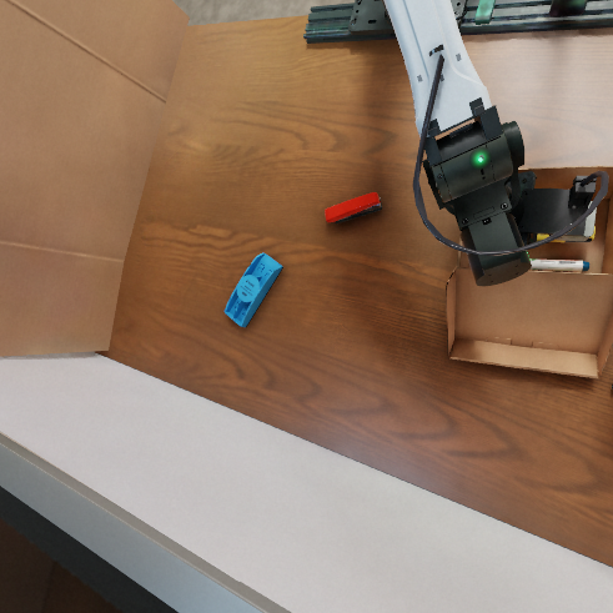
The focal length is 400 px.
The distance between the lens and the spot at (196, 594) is 324 millimetres.
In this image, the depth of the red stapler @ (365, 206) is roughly 677 millimetres.
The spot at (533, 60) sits 616 millimetres from the camera.
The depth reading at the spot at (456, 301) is 568 millimetres.
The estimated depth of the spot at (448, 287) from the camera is 526 millimetres.
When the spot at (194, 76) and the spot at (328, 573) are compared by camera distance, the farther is the spot at (194, 76).
